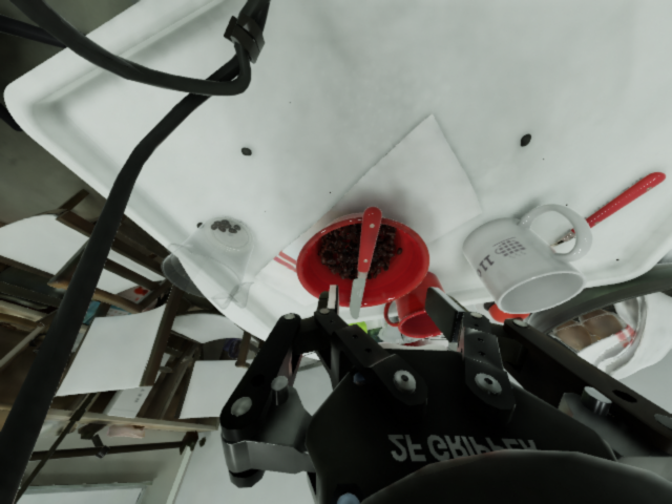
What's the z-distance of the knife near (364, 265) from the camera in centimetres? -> 23.0cm.
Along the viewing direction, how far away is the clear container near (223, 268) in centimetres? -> 28.6cm.
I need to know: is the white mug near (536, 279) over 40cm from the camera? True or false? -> False.
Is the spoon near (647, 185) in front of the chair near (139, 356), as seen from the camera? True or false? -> True.
